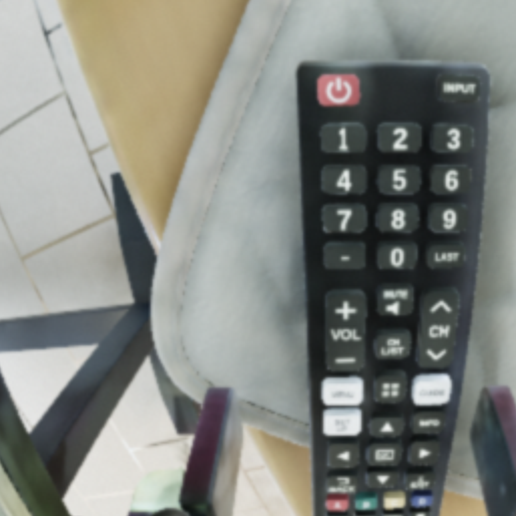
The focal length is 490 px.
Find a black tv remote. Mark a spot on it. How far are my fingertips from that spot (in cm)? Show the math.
Where the fingertips would meet: pixel (356, 395), depth ≈ 13.3 cm
Black tv remote: pixel (404, 304), depth ≈ 11.4 cm
Forward = object depth - fingertip depth = 11.4 - 13.3 = -1.9 cm
Right of the fingertips ≈ 1.0 cm
Down from the fingertips ≈ -2.4 cm
Total distance = √(forward² + right² + down²) = √((-1.9)² + 1.0² + (-2.4)²) = 3.2 cm
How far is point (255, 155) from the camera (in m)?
0.12
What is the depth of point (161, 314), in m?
0.14
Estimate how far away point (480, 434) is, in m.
0.12
